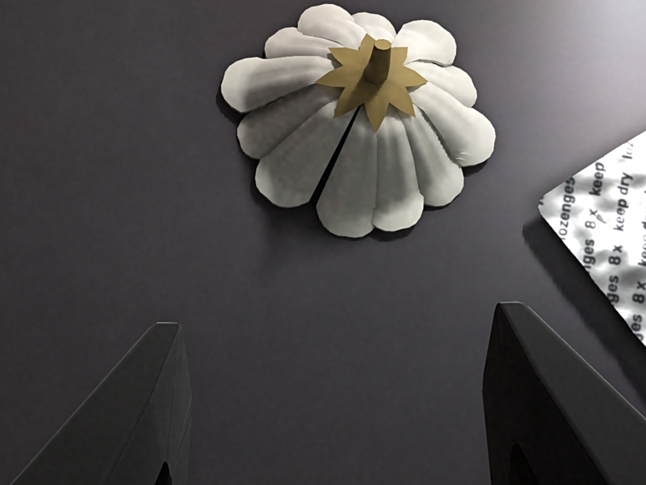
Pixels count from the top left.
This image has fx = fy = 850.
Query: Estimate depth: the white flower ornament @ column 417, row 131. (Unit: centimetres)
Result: 18.4
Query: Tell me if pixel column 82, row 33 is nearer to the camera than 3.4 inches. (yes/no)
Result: no
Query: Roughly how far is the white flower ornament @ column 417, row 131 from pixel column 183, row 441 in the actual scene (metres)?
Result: 0.107
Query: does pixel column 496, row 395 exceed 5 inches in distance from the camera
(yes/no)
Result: no
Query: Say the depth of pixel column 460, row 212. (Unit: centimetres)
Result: 19.7
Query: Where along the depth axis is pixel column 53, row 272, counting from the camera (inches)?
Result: 7.6
